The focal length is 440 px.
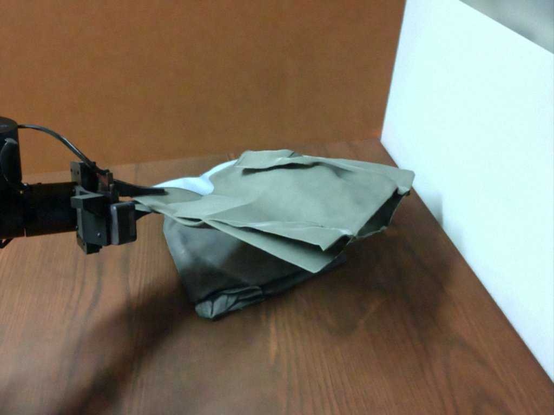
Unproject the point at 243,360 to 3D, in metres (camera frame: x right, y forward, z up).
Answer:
(-0.045, 0.587, -0.202)

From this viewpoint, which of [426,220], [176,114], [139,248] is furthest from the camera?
[176,114]

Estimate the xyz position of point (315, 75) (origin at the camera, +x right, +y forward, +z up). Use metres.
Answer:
(0.078, 0.891, 0.265)

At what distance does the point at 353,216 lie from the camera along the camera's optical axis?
50.0 cm

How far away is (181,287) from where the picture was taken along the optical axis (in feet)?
2.224

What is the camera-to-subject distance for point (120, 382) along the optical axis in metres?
0.561

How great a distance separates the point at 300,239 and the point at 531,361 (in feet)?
1.328

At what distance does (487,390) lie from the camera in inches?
22.08

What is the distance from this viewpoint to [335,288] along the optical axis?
26.83 inches

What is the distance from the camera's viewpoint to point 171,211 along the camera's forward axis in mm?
488

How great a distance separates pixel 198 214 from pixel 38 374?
315 millimetres

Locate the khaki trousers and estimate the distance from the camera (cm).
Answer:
(356,194), 53.8 cm

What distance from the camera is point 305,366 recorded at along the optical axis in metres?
0.582

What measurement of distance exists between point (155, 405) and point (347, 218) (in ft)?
1.062

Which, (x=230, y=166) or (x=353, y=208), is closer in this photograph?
(x=353, y=208)

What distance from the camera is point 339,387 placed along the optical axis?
0.561 m

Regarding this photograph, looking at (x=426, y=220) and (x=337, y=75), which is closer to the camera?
(x=426, y=220)

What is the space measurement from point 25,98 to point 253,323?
0.575 metres
